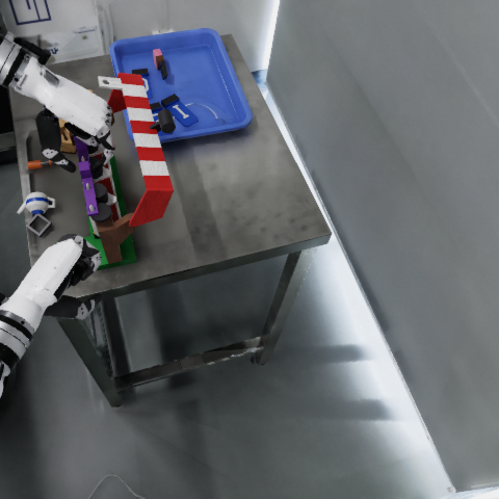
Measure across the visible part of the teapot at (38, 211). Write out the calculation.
True size ≈ 6.8 cm
Edges: (28, 228), (48, 196)
Apparent size = sqrt((48 - 28)^2 + (228 - 196)^2) = 38 px
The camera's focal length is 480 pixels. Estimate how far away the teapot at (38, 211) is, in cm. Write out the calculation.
Distance = focal length * true size / apparent size = 480 * 6.8 / 38 = 85.9 cm
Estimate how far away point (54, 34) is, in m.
1.69
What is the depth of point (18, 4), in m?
1.61
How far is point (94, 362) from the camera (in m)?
1.08
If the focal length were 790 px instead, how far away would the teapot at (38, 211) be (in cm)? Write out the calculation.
Distance = focal length * true size / apparent size = 790 * 6.8 / 38 = 141.4 cm
